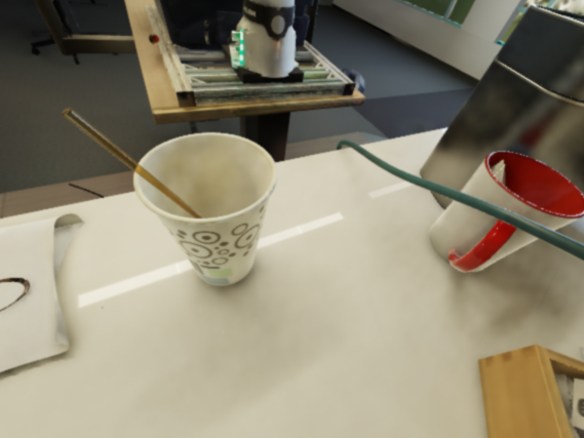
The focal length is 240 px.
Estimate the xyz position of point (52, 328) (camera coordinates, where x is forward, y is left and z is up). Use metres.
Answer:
(0.189, 0.177, -0.082)

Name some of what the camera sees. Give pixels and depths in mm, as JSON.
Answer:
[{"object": "spoon", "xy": [18, 280], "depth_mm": 208}, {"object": "white paper towel sheet", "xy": [3, 340], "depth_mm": 182}]

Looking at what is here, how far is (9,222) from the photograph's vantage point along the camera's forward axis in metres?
0.252

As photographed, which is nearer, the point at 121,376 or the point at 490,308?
the point at 121,376

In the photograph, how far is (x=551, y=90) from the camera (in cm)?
21.5

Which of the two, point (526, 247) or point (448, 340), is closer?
point (448, 340)

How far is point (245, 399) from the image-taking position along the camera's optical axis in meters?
0.182

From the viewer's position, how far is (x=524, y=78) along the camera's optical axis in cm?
23.4

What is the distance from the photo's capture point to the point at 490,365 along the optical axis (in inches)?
7.93

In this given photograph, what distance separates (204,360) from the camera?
0.641 ft

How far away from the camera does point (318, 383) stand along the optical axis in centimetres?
19.3

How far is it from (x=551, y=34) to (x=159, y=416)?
452 mm

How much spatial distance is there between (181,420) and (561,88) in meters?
0.414

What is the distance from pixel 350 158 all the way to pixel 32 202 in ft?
5.443

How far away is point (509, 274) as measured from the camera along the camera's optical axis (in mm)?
284

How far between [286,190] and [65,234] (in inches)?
9.29

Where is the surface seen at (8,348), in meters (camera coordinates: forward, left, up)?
(0.180, 0.198, -0.091)

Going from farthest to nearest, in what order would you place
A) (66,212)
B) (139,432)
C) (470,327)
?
(66,212) → (470,327) → (139,432)
